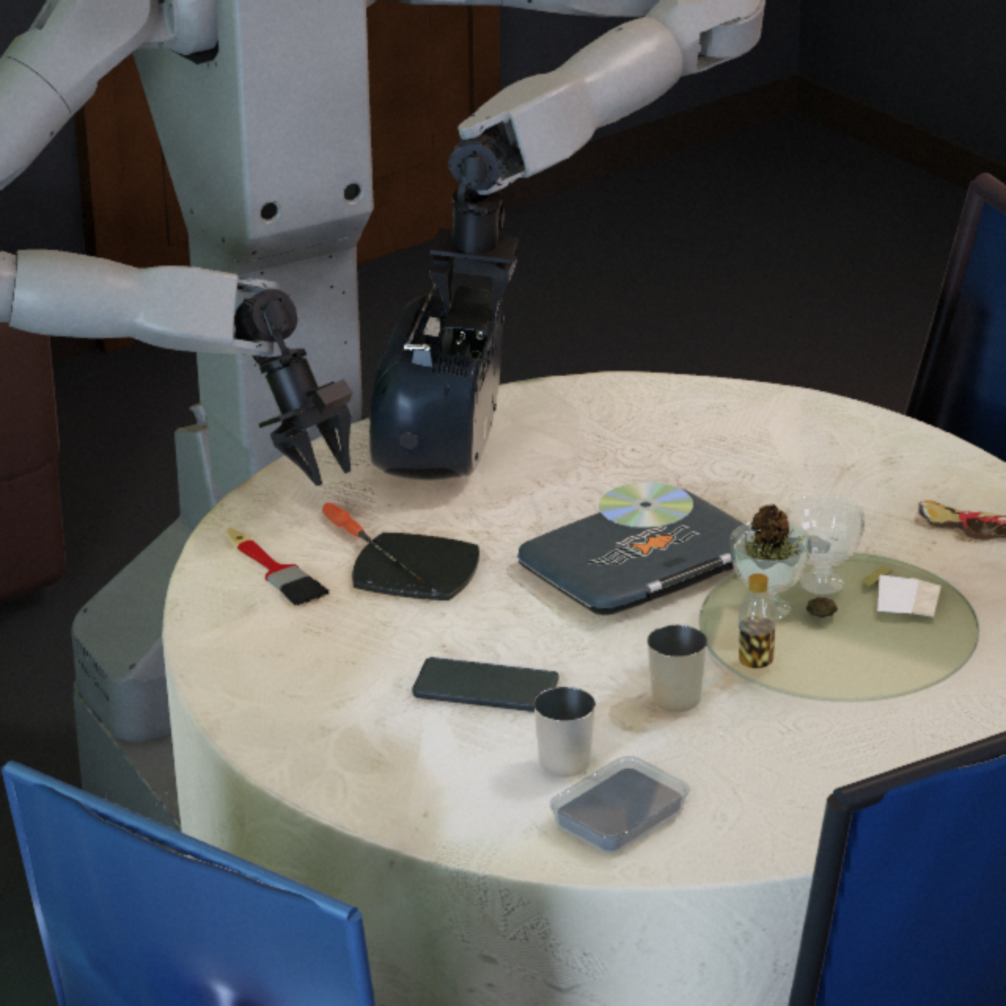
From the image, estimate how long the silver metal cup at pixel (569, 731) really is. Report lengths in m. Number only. 0.10
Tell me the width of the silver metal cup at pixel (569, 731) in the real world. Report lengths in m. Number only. 0.06
